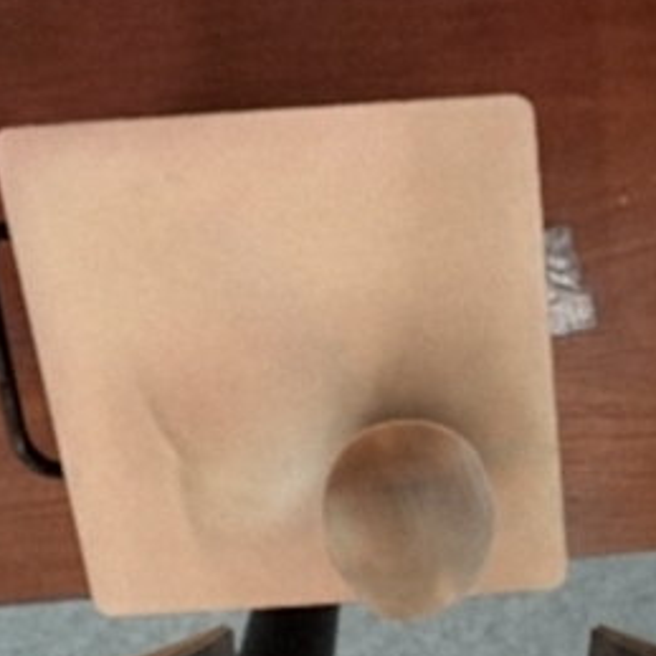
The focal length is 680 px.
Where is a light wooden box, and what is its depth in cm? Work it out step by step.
Pixel: (203, 358)
Edges: (43, 373), (549, 340)
Apparent span = √((549 - 43)² + (373 - 340)²) = 507 px
Actual span ≈ 15.4 cm
Depth = focal length · actual span / apparent span = 680 · 15.4 / 507 = 20.7 cm
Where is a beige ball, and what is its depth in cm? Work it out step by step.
Pixel: (403, 485)
Edges: (321, 520), (496, 520)
Apparent span = 496 - 321 = 175 px
Actual span ≈ 4.5 cm
Depth = focal length · actual span / apparent span = 680 · 4.5 / 175 = 17.5 cm
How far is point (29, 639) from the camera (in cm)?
124.5
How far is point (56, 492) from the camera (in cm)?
32.6
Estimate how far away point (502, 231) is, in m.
0.20
